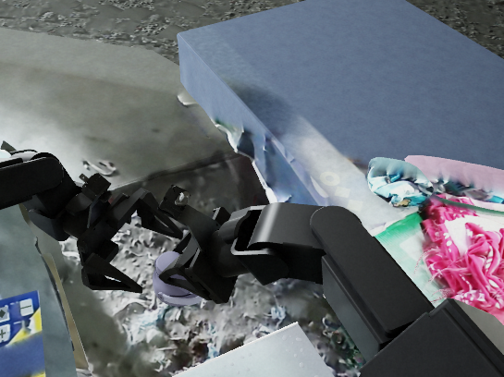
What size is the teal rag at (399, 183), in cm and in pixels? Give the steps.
Actual span ≈ 9.2 cm
Edges: (367, 178), (433, 189)
Span in the image = √((433 - 367)² + (189 - 178)²) = 67 px
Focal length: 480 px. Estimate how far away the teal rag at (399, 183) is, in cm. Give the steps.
Distance = focal length · actual span / span in the image = 480 · 9.2 / 67 = 65.9 cm
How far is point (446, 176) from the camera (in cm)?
71.6
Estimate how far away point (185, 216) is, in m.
0.539
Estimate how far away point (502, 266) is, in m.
0.570
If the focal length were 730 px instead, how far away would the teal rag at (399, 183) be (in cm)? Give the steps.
Distance = focal length · actual span / span in the image = 730 · 9.2 / 67 = 100.2 cm
